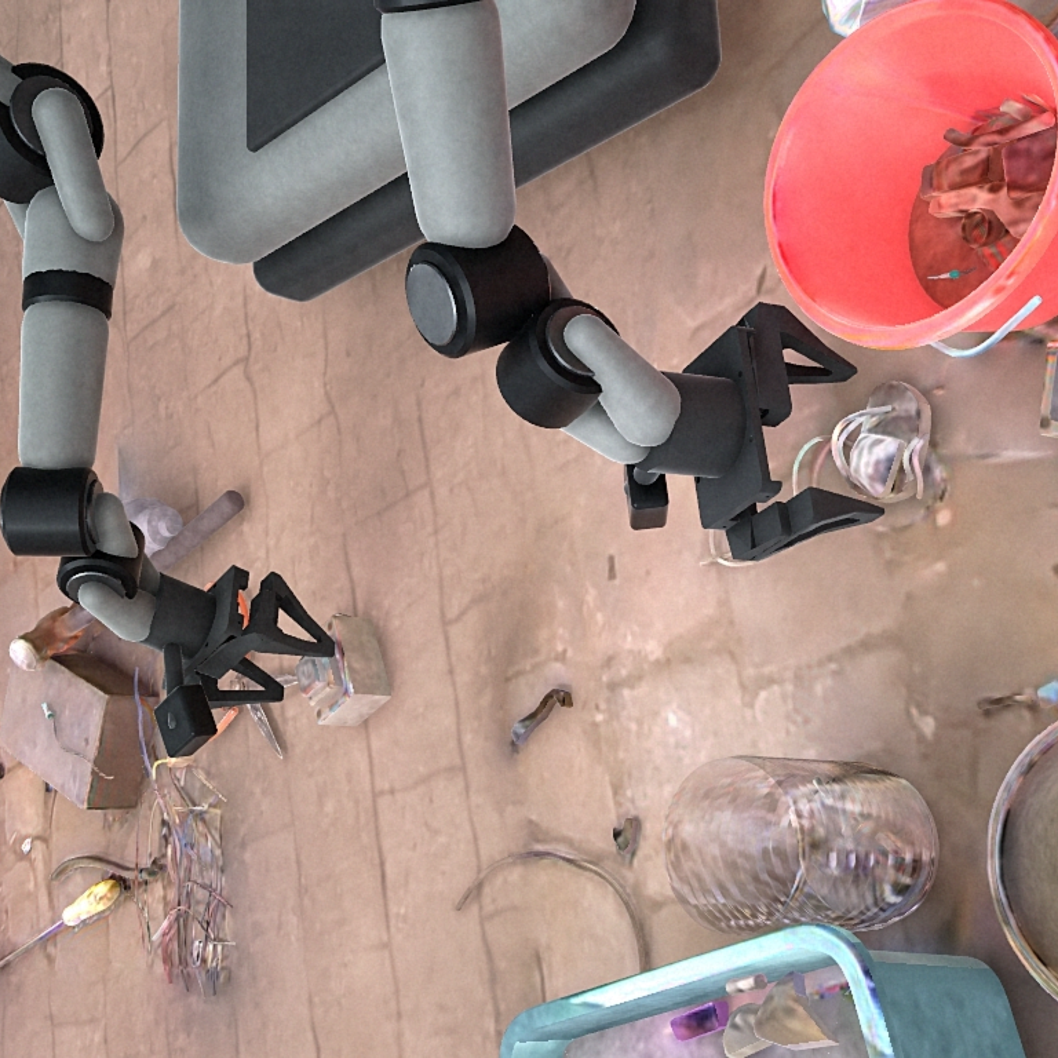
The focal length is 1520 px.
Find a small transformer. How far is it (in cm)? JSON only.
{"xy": [345, 677], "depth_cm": 123.1}
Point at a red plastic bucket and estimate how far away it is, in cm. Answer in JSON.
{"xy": [828, 138], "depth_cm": 86.1}
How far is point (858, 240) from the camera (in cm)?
87.9
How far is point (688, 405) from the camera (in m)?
0.82
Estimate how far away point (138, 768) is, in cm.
152.1
